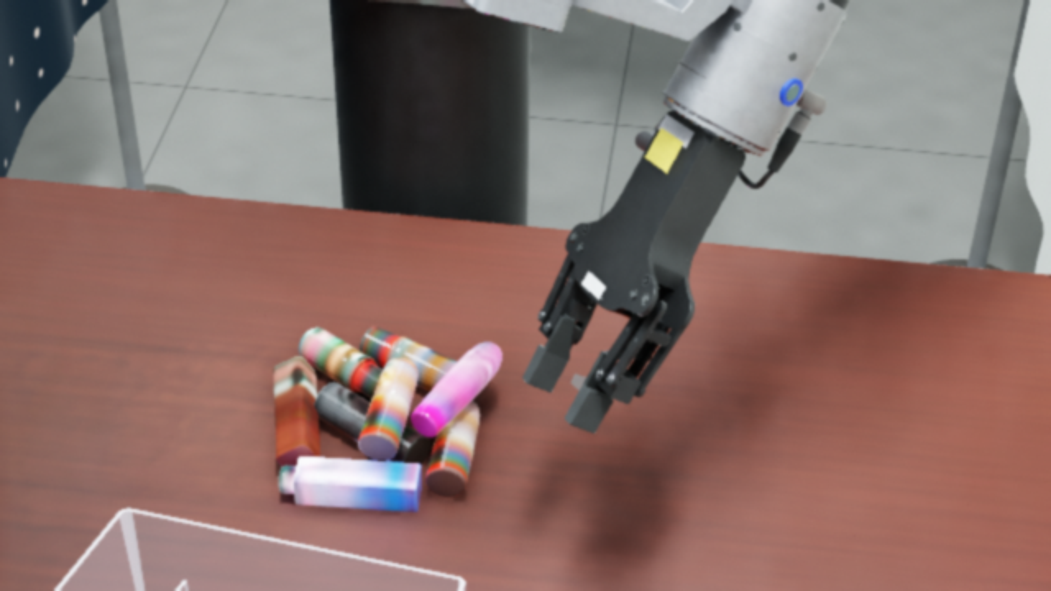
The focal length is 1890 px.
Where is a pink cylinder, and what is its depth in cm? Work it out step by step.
Location: (439, 409)
Opposite edges: (416, 429), (457, 388)
Size in the image = √((457 − 416)² + (429 − 388)²) = 58 px
Physical size ≈ 3.2 cm
Depth = focal length × physical size ÷ size in the image = 1890 × 3.2 ÷ 58 = 104.3 cm
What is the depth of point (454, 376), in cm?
104.1
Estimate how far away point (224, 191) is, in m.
2.440
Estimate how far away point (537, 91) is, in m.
2.620
